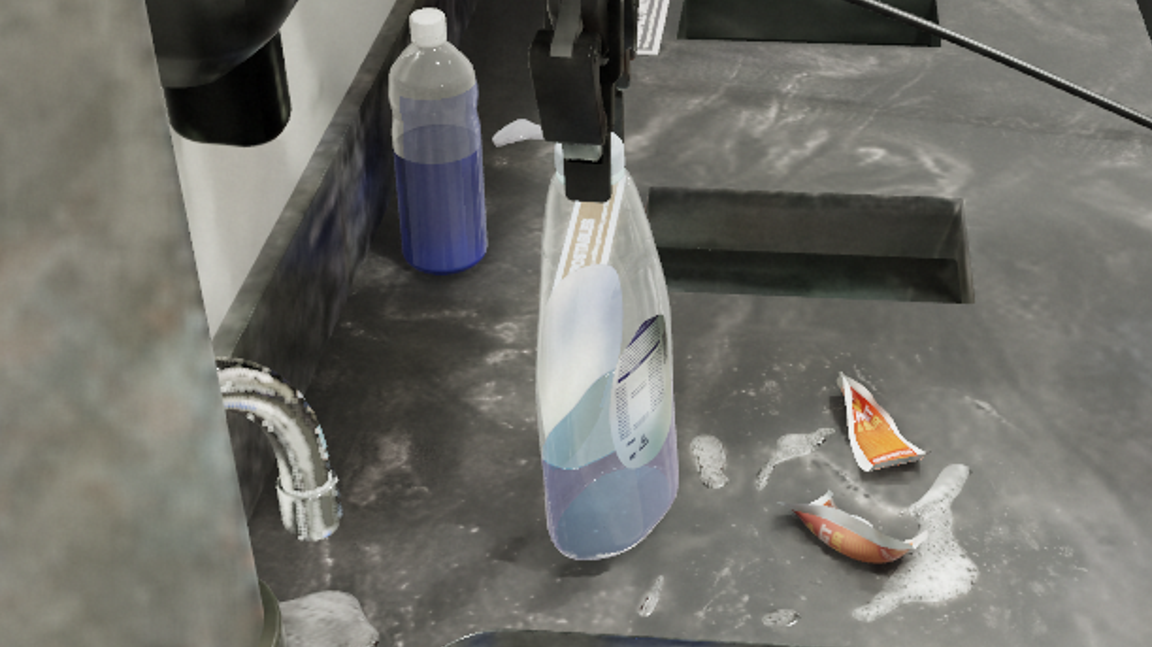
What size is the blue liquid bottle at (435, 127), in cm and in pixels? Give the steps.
Physical size ≈ 15.9 cm
Edges: (430, 47), (445, 275)
Size in pixels = sqrt((445 - 430)^2 + (275 - 47)^2) = 228 px
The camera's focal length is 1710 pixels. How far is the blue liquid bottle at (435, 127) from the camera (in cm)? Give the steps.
Depth = focal length * physical size / size in pixels = 1710 * 15.9 / 228 = 119.2 cm
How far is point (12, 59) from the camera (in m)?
0.273
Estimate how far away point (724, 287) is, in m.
1.356
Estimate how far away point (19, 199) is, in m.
0.277
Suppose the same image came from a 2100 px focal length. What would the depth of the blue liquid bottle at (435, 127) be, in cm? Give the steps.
Depth = focal length * physical size / size in pixels = 2100 * 15.9 / 228 = 146.4 cm
